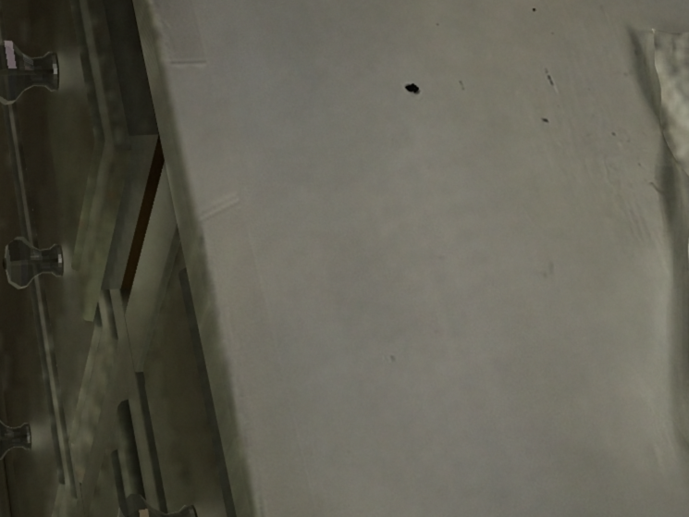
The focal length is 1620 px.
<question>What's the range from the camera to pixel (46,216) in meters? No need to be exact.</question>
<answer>1.01m.</answer>
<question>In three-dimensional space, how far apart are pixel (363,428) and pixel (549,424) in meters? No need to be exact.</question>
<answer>0.07m.</answer>
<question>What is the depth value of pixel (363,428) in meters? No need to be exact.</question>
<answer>0.54m.</answer>
